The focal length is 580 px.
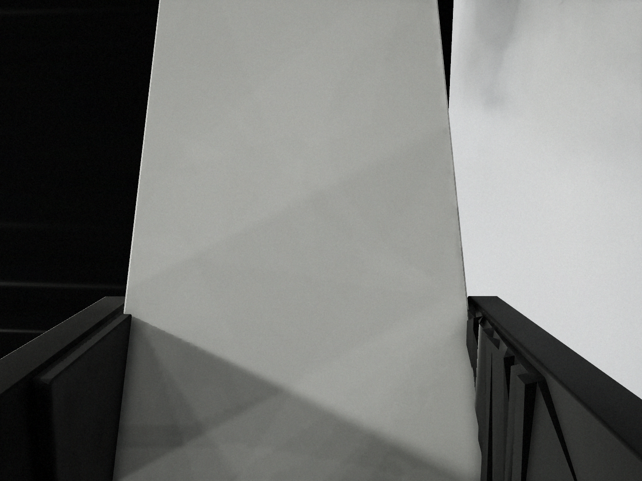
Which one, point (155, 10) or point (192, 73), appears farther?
point (155, 10)

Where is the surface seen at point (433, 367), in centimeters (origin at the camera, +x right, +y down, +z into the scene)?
(2.1, 2.4, 11.1)

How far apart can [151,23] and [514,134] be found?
4.866 feet

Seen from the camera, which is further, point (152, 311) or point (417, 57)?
point (417, 57)

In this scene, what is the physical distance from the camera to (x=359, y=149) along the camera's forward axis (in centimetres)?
12.7

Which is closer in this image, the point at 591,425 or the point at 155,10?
the point at 591,425

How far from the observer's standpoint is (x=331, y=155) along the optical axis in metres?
0.13

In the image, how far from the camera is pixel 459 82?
0.63 m

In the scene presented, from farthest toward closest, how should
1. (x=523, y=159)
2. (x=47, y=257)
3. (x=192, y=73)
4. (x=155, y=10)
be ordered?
(x=47, y=257) → (x=155, y=10) → (x=523, y=159) → (x=192, y=73)

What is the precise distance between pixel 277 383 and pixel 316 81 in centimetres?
6.8

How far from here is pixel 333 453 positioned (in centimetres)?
10.5

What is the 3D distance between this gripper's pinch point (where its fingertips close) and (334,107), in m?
0.06

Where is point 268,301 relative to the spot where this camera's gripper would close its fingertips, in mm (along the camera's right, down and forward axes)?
(-6, -14, -12)

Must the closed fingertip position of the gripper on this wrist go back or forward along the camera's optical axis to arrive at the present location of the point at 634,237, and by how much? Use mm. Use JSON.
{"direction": "forward", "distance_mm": 153}

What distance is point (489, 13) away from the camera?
1.712 feet

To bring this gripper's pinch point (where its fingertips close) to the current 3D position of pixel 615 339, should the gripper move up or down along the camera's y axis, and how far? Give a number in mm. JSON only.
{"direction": "down", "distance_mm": 25}

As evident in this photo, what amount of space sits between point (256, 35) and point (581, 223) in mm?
261

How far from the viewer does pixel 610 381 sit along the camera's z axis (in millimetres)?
78

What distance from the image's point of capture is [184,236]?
120 millimetres

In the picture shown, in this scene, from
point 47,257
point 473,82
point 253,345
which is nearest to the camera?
point 253,345

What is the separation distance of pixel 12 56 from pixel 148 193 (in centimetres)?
194.6

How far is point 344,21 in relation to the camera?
140 mm

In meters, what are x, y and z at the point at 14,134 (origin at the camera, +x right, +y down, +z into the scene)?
(-0.952, -0.331, 1.802)

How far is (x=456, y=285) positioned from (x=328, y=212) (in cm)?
3.0

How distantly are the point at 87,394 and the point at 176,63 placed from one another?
7.9 cm

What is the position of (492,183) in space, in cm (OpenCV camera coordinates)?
(15.0, -5.0, 50.8)

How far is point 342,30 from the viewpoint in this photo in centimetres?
13.9
